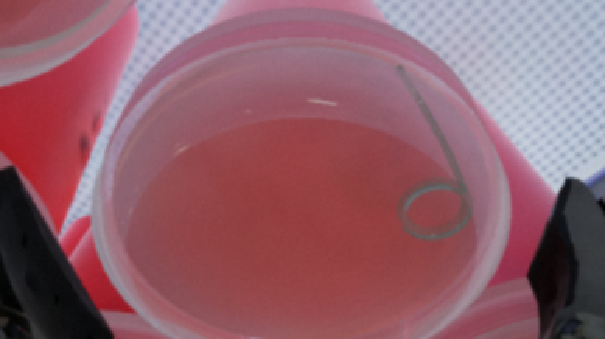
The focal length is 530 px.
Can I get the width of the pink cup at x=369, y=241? 3.3 inches.
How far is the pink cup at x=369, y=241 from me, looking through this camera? 4.2 inches.
